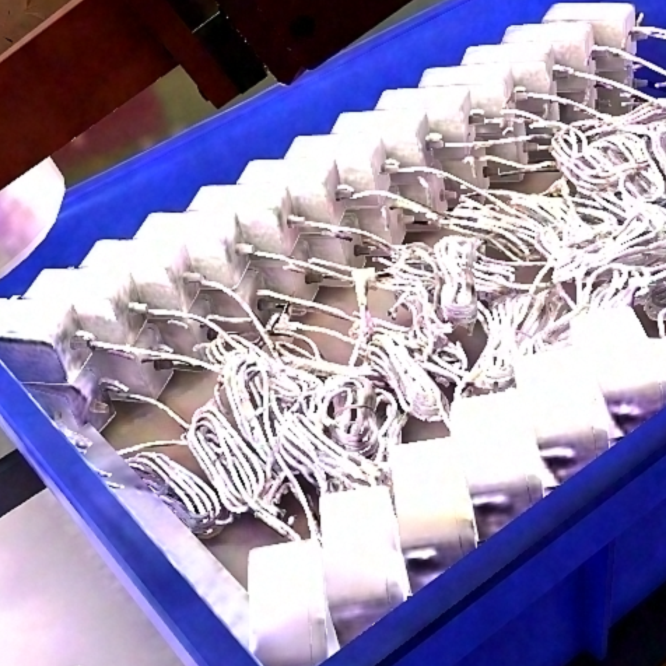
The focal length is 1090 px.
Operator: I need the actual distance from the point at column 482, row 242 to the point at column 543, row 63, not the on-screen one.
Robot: Approximately 13.5 cm.
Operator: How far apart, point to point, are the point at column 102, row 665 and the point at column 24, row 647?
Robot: I'd say 4.0 cm.
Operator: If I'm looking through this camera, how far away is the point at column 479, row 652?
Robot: I'd estimate 36.6 cm.
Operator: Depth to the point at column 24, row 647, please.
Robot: It's roughly 46.2 cm from the lens.
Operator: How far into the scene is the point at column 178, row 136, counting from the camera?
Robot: 60.6 cm.
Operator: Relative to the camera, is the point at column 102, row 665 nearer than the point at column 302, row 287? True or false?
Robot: true
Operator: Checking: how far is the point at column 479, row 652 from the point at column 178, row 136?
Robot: Around 34.9 cm, point to point.
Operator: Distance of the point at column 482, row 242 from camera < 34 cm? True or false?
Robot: false
